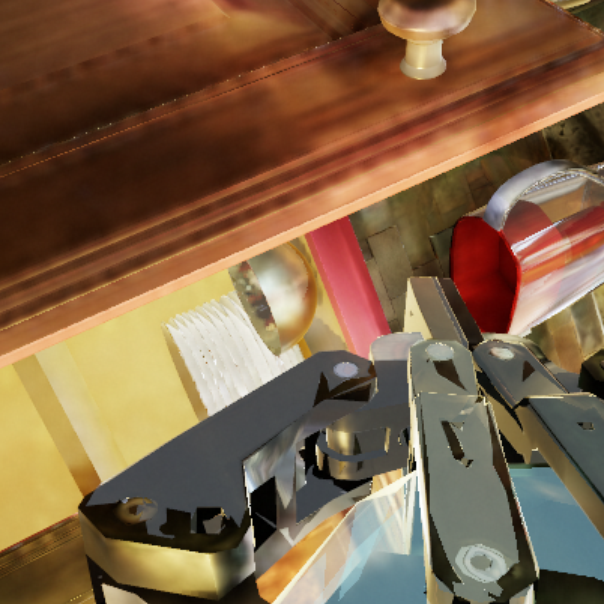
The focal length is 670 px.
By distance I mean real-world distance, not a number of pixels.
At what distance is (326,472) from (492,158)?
996 mm

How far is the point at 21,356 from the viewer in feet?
0.61

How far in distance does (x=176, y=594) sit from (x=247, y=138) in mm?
156

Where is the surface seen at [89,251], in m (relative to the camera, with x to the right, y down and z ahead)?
(-0.059, -0.014, 0.189)

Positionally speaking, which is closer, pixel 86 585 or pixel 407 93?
pixel 407 93

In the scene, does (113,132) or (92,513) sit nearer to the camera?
(92,513)

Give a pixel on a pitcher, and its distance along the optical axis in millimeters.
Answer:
(573, 251), 872 millimeters

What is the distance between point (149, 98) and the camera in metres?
0.25

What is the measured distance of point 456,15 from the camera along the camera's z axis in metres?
0.21

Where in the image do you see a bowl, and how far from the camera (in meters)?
(286,277), 0.572 meters

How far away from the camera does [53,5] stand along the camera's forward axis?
28.7 centimetres

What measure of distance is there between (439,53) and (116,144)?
0.356 feet

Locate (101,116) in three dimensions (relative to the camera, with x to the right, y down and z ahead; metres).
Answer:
(-0.072, -0.066, 0.245)

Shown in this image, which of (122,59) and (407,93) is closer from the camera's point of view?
(407,93)

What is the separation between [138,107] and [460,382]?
0.18 m

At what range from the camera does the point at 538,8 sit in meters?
0.25

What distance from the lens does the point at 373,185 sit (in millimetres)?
211

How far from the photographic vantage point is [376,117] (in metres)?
0.21

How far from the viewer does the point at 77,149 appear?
0.22 metres
